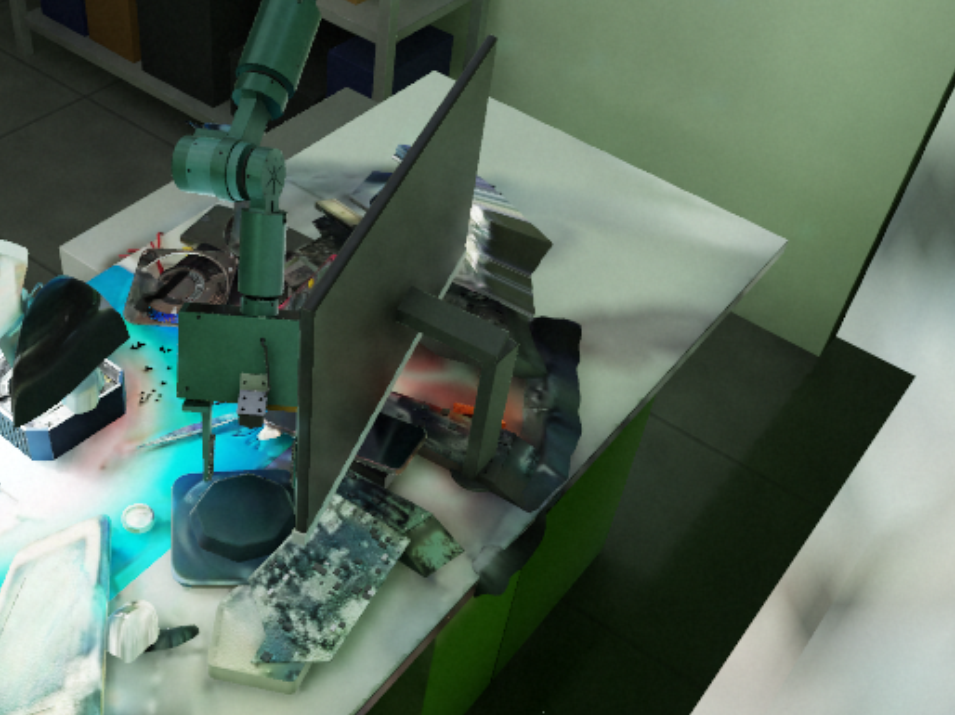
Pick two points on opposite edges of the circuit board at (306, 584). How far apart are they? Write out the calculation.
Physical size ≈ 10.9 cm
Opposite edges: (267, 559), (358, 619)
Apparent size = √((358 − 267)² + (619 − 559)²) = 109 px
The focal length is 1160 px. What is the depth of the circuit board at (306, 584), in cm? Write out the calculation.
Distance from the camera = focal length × physical size ÷ apparent size = 1160 × 10.9 ÷ 109 = 116.0 cm
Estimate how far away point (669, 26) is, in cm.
243.0
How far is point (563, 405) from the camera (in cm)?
132.0
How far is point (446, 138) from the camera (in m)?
1.082
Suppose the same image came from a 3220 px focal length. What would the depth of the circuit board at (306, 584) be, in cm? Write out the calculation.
Distance from the camera = focal length × physical size ÷ apparent size = 3220 × 10.9 ÷ 109 = 322.0 cm
